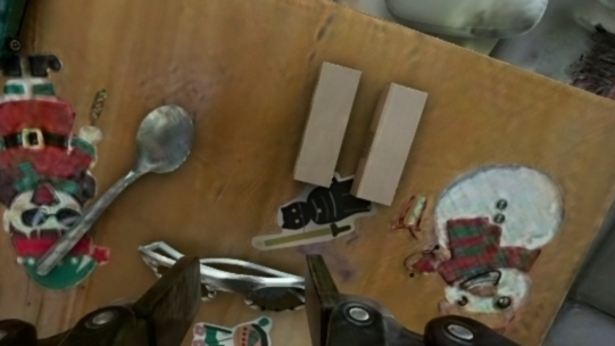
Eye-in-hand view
Q1. Determine whether the wooden block near (x=309, y=167) is wider than 60 millimeters. True or false?
A1. False

Q2. Compute the real length of the wooden block near (x=309, y=167). (Unit: millimetres)
A2. About 75 millimeters

